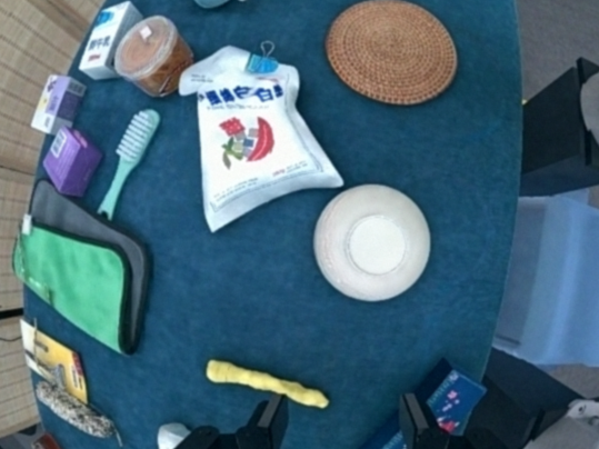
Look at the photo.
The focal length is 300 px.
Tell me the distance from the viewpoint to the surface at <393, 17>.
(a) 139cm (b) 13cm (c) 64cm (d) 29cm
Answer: d
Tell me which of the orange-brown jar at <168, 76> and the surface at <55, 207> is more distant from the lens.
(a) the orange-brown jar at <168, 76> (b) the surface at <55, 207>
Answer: b
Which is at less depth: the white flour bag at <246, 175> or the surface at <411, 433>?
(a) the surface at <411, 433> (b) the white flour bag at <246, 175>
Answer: a
